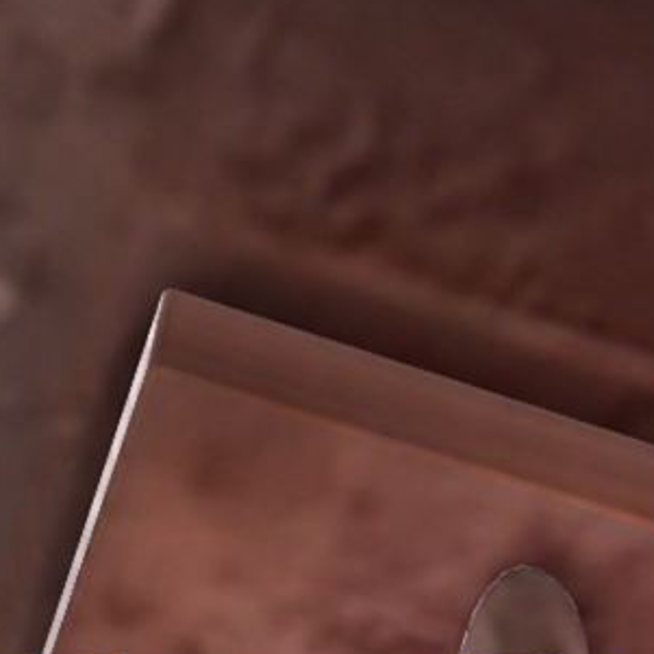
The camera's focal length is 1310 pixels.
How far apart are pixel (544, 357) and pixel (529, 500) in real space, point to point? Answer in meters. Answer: 0.031 metres
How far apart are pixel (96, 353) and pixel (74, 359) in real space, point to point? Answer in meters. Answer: 0.003 metres
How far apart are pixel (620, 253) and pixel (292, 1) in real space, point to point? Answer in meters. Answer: 0.059 metres
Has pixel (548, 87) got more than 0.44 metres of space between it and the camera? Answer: no
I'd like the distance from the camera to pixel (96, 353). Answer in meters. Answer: 0.194 metres
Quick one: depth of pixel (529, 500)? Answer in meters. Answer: 0.173 metres
